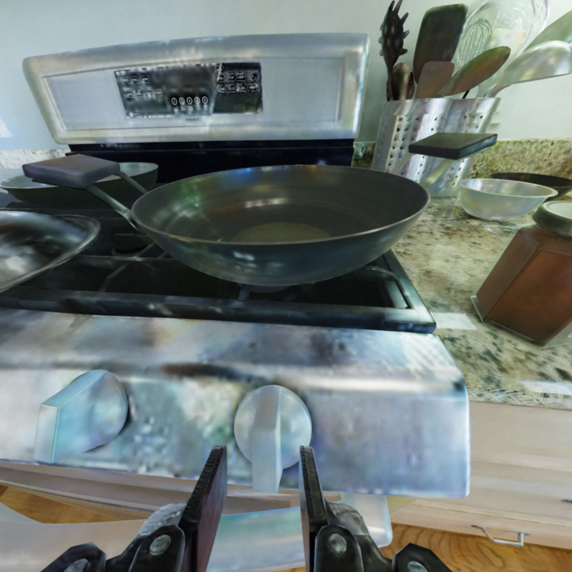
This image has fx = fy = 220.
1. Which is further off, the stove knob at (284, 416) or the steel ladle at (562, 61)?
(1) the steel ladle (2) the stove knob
1
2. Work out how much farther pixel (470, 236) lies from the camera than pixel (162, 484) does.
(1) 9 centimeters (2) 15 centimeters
2
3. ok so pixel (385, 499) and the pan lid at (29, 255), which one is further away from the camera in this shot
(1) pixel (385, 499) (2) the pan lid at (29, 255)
2
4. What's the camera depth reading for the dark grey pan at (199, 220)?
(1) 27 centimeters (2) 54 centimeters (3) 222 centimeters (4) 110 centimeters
1
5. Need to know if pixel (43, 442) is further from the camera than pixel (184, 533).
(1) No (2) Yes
2
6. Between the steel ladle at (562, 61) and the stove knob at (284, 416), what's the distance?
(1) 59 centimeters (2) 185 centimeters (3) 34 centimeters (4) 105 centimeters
1
